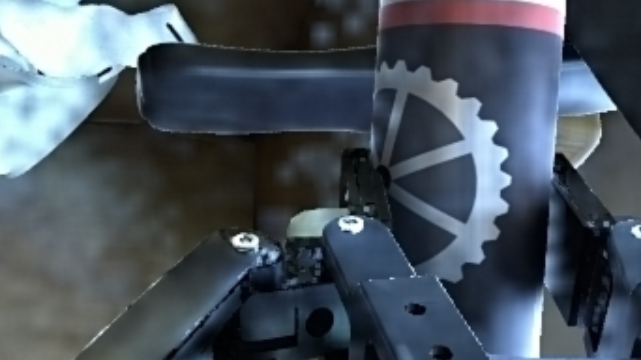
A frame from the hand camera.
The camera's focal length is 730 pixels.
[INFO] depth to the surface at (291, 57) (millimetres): 288
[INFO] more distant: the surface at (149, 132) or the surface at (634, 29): surface at (149, 132)
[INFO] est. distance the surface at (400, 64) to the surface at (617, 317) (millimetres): 63
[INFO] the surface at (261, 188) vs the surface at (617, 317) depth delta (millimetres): 780
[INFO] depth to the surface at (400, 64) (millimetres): 149
